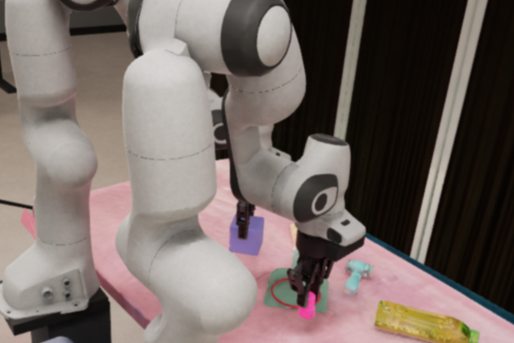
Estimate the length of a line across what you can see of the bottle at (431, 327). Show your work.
Real span: about 19.3 cm
Edges: (376, 313), (470, 337)
Span in pixels = sqrt((470 - 376)^2 + (337 - 313)^2) = 97 px
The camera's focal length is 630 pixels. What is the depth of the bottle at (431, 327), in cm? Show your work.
Depth = focal length * real span / span in pixels = 630 * 19.3 / 97 = 125.4 cm
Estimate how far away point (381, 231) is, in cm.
237.5
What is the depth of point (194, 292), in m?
0.791
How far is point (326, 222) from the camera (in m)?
1.134
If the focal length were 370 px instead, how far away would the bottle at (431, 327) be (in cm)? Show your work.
Depth = focal length * real span / span in pixels = 370 * 19.3 / 97 = 73.6 cm
